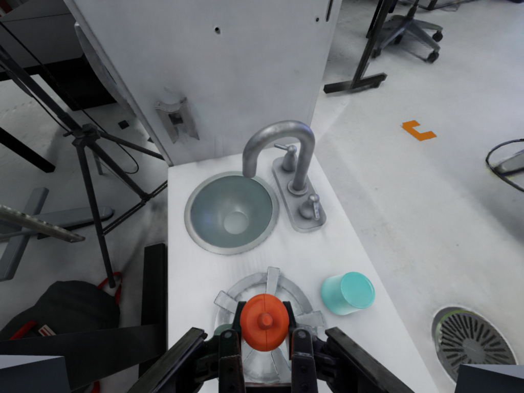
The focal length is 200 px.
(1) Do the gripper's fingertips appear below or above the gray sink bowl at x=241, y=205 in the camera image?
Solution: Below.
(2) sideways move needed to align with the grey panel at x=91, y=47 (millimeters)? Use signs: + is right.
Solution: -212
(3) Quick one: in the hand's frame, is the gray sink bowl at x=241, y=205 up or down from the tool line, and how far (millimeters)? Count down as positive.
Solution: -73
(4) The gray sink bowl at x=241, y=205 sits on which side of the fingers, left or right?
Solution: left
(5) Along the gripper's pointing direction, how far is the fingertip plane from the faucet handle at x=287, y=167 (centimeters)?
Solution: 19.5
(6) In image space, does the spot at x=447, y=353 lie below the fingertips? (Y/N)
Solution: Y.
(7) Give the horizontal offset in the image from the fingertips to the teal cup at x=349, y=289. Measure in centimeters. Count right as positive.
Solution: 9.6
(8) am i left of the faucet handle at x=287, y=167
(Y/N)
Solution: Y.
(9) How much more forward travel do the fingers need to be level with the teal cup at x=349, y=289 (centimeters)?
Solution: 4.9
